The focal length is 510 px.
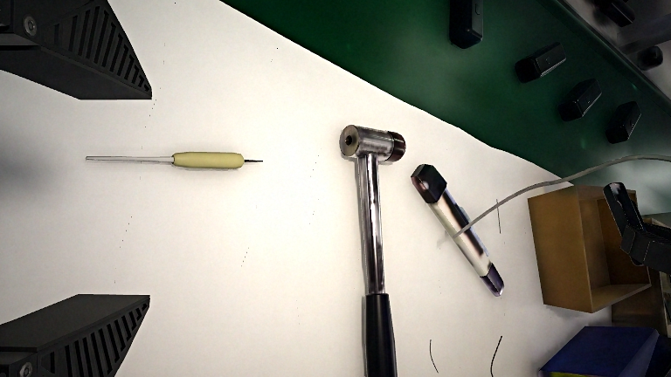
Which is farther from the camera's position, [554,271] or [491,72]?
[491,72]

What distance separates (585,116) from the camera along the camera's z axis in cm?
81.8

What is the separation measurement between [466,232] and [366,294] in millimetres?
150

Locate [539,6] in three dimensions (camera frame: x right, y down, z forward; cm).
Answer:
(30.9, -27.6, 78.0)

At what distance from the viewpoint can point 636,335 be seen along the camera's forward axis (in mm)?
606

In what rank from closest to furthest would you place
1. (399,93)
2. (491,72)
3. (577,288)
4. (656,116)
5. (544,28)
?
(399,93) < (577,288) < (491,72) < (544,28) < (656,116)

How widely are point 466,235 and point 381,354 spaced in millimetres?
172

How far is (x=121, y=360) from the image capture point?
0.167 meters

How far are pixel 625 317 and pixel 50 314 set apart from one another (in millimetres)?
761

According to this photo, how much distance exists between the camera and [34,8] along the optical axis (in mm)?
123

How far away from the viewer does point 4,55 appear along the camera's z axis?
0.429ft

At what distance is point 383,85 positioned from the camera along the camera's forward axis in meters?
0.523

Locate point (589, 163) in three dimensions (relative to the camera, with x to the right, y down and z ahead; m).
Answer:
(0.393, -0.039, 0.798)

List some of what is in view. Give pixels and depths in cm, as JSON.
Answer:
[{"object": "black rectangular block", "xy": [464, 30], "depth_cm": 58.7}]

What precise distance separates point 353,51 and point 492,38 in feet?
0.862

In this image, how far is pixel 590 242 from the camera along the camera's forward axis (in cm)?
72.4

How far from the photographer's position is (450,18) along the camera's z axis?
0.609 metres

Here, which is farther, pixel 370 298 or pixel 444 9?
pixel 444 9
